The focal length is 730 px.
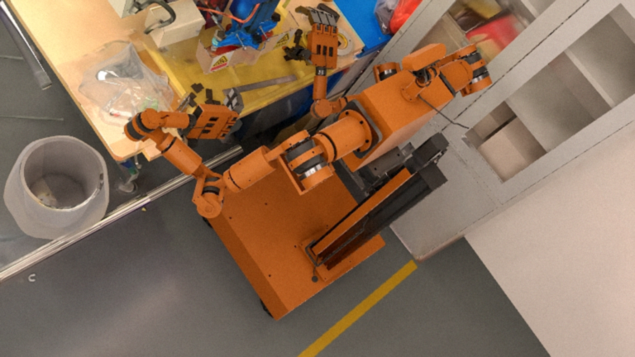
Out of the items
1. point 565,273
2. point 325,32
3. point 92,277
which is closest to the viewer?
point 325,32

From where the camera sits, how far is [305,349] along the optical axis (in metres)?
3.226

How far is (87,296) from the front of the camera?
2954mm

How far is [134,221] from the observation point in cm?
316.2

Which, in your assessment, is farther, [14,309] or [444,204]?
[444,204]

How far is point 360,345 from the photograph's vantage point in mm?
3341

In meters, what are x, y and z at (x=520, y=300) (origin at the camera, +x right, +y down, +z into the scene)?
(1.034, 0.622, 3.721)

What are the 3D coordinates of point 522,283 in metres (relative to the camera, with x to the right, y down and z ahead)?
(1.026, 0.529, 3.661)

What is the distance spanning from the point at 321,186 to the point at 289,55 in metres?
0.692

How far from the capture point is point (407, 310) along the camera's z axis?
351.2 cm

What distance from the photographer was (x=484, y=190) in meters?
3.078

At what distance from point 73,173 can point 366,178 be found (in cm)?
132.4

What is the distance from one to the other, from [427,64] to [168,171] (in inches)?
61.41

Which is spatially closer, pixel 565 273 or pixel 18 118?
pixel 18 118

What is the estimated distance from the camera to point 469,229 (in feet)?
10.690

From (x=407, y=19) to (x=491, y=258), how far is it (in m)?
1.395

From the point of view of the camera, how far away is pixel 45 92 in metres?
3.246

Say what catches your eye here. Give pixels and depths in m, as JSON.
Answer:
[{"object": "flat light grey ring", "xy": [341, 53], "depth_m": 2.944}, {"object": "grey plastic bag", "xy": [386, 10], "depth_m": 3.094}, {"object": "bucket", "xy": [45, 192], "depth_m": 3.056}, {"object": "grey metal ruler", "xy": [282, 81], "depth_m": 2.779}]
